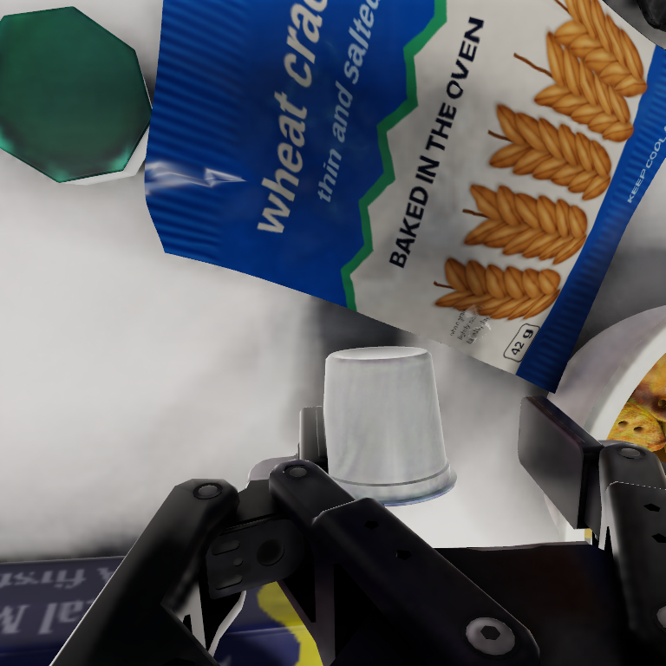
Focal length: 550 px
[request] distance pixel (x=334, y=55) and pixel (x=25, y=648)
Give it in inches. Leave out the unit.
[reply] 7.5
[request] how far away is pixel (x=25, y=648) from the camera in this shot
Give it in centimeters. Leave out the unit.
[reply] 15.8
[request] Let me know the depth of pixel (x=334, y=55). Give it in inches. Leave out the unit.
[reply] 6.0
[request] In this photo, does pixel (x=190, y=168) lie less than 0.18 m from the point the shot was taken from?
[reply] Yep
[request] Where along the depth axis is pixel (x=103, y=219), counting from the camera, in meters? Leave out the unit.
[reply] 0.176
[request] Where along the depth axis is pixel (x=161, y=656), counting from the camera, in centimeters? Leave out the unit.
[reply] 7.1
